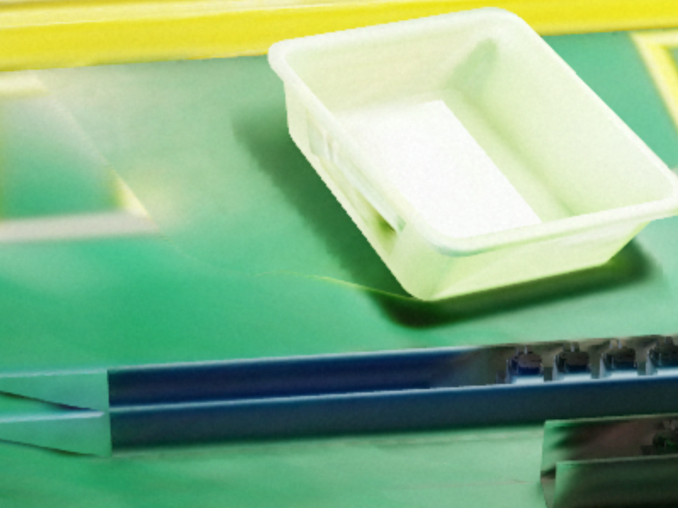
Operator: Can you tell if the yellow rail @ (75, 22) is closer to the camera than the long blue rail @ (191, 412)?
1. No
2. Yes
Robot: 1.
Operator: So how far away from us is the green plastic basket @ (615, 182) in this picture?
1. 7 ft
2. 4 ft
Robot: 1.
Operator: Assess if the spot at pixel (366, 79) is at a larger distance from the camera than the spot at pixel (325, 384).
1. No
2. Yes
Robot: 2.
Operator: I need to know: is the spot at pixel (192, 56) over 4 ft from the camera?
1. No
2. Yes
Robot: 2.
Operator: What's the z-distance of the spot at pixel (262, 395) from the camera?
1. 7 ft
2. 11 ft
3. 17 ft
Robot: 1.
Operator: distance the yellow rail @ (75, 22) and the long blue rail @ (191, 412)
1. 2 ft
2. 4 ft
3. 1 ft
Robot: 1.
